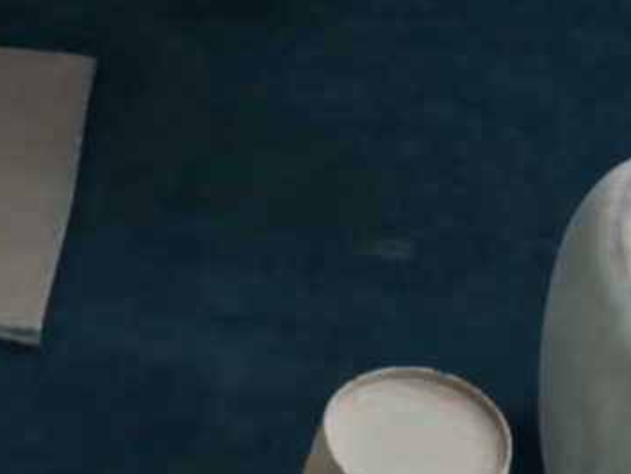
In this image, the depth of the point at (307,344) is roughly 83.1 cm.
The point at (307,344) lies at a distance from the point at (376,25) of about 19.2 cm.
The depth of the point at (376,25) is 97.5 cm.
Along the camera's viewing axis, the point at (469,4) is 99.4 cm out.
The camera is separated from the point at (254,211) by 87.9 cm.
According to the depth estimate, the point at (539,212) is 90.0 cm from the camera.
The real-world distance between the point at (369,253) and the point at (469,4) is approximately 16.7 cm.
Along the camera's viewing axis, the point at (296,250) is 86.6 cm out.
